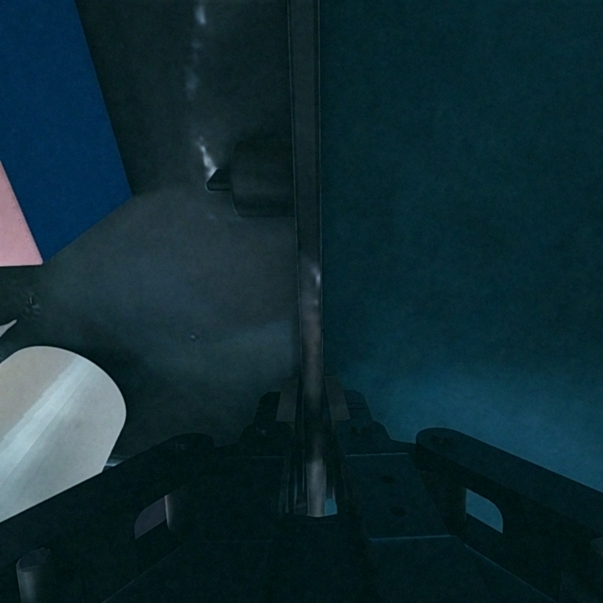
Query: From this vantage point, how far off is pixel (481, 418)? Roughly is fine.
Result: 18 cm.
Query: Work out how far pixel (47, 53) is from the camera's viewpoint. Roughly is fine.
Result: 10 cm.
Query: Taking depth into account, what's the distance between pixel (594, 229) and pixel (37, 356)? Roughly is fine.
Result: 19 cm.
